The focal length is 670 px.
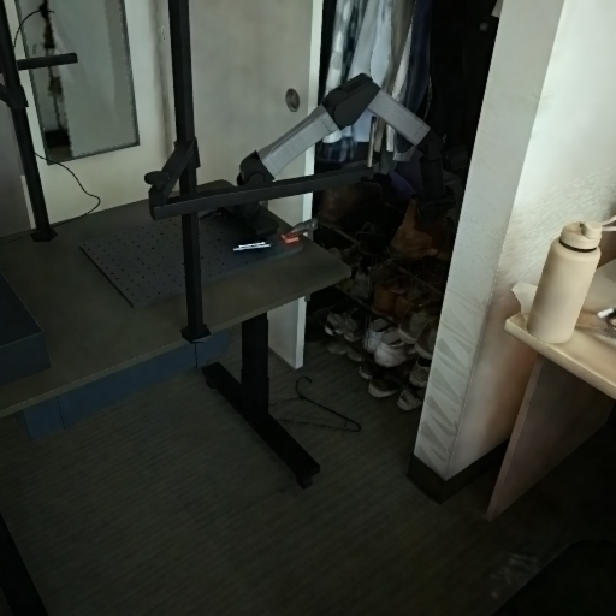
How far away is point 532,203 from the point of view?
1.45 m

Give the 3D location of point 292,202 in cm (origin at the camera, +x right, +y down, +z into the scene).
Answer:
(-4.6, -32.5, 206.2)

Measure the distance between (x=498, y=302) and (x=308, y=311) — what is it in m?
1.04

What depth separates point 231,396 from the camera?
85.73 inches

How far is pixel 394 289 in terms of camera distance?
223.5cm

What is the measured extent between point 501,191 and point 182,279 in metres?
0.72

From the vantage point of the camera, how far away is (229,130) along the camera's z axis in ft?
7.23

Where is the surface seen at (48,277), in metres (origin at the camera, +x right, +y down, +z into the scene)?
(-0.587, -0.069, 1.514)

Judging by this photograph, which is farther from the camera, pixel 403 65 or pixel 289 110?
pixel 289 110

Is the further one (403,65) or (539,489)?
(539,489)

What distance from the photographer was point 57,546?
178.5 centimetres

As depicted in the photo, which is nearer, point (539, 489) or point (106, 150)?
point (539, 489)

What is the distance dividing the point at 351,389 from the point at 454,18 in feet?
4.08

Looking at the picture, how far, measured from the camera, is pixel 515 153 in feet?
4.45

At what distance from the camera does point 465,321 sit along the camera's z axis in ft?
5.34

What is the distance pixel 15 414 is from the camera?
1.38 m

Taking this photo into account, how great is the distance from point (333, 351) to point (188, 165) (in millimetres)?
1463
